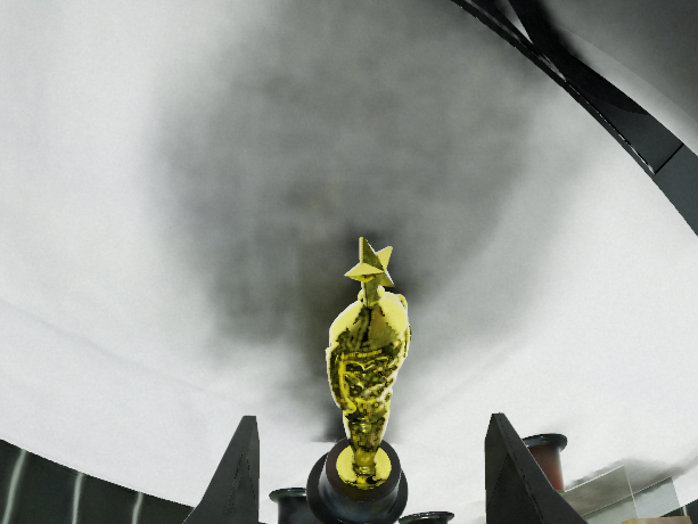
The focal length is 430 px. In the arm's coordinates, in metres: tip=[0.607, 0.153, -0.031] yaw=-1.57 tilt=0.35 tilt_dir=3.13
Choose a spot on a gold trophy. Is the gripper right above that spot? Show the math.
Gold trophy: pixel (368, 507)
Going straight down, the gripper lands at: (372, 388)
Gap right in the picture ≈ 0.004 m
Gap up in the picture ≈ -0.075 m
Picture right, in the arm's axes = (cos(yaw), sin(yaw)) = (cos(-1.57), sin(-1.57)) = (0.001, -1.000)
Picture up, in the arm's axes = (-sin(yaw), cos(yaw)) = (1.000, 0.001)
Move = gap right × picture right + gap up × picture up = 0.004 × (0.001, -1.000) + (-0.075) × (1.000, 0.001) = (-0.075, -0.004) m
Target = tip + move = (0.607, 0.153) + (-0.075, -0.004) = (0.532, 0.149) m
Length of the move = √((-0.075)² + (-0.004)²) = 0.075 m
Lined up (within 0.02 m)? 0.075 ≥ 0.02, so no
